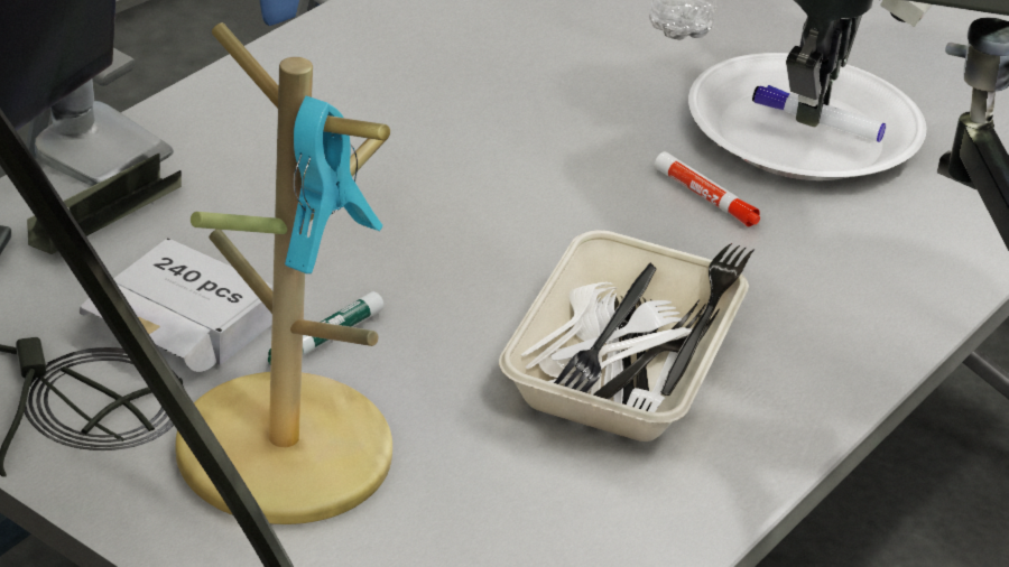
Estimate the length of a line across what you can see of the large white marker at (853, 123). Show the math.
Actual size ≈ 6.1 cm
Edges: (821, 114), (884, 133)
Size in pixels = √((884 - 821)² + (133 - 114)²) = 66 px
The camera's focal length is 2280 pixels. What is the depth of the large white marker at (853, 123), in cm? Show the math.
Depth = focal length × actual size / size in pixels = 2280 × 6.1 / 66 = 210.7 cm
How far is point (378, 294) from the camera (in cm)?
189.8
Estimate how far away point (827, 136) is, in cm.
217.5
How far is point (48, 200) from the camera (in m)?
0.833
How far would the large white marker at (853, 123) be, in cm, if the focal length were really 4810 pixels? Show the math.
Depth = focal length × actual size / size in pixels = 4810 × 6.1 / 66 = 444.6 cm
